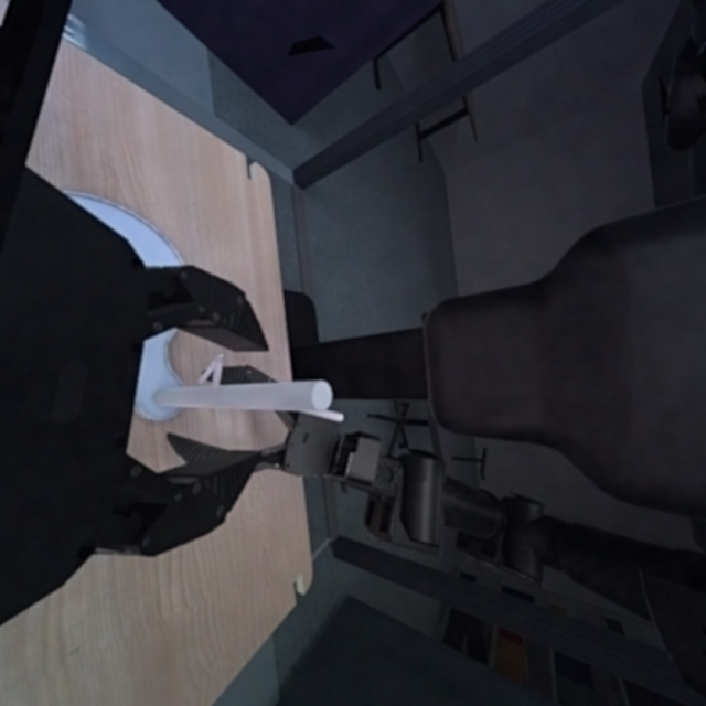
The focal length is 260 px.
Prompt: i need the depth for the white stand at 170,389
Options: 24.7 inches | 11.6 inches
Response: 11.6 inches

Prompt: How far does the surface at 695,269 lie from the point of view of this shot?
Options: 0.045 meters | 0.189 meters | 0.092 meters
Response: 0.189 meters

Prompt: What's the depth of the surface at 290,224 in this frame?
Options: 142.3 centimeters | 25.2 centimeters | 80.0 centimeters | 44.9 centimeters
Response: 142.3 centimeters

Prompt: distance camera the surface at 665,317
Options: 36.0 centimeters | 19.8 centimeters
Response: 19.8 centimeters

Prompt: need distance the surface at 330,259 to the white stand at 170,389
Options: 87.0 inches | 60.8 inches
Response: 60.8 inches

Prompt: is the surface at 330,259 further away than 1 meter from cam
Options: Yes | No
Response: Yes

